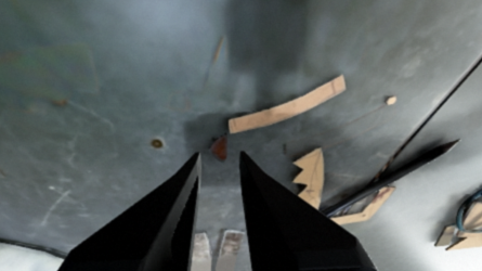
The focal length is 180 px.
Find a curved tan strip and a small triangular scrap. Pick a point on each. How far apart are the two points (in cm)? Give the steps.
Curved tan strip: at (284, 110), depth ~ 12.7 cm
Small triangular scrap: at (222, 152), depth ~ 14.2 cm
Offset in the image plane ~ 5.6 cm
Depth offset = 14.2 - 12.7 = 1.5 cm
Straight-line distance = sqrt(offset in the image plane**2 + depth offset**2) = sqrt(5.6**2 + 1.5**2) = 5.8 cm
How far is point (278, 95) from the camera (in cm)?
12.4
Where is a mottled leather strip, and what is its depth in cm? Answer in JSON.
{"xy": [226, 249], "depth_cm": 21.6}
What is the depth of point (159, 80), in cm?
11.3
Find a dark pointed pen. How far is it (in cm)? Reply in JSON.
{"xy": [432, 156], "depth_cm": 15.5}
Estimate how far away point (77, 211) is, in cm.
16.8
